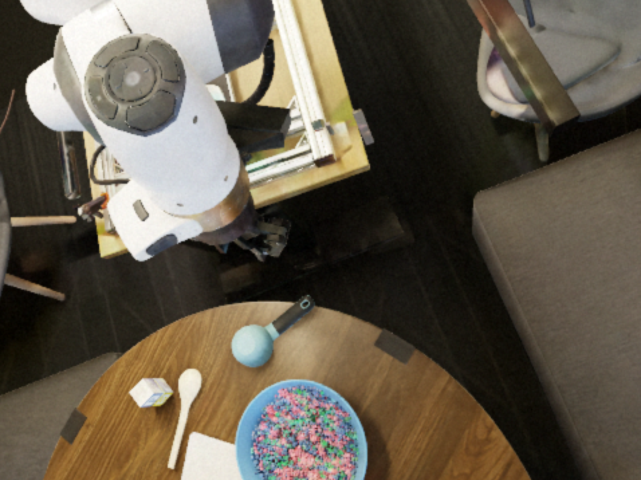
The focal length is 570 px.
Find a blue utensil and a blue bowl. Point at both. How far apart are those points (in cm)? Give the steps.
Blue utensil: at (255, 353), depth ≈ 81.1 cm
Blue bowl: at (244, 444), depth ≈ 76.6 cm
Gap across the image ≈ 11.5 cm
Depth gap = 81.1 − 76.6 = 4.5 cm
Straight-line distance = √(gap across the image² + depth gap²) = √(11.5² + 4.5²) = 12.3 cm
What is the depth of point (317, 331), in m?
0.820
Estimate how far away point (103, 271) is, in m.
2.207
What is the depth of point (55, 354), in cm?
219.1
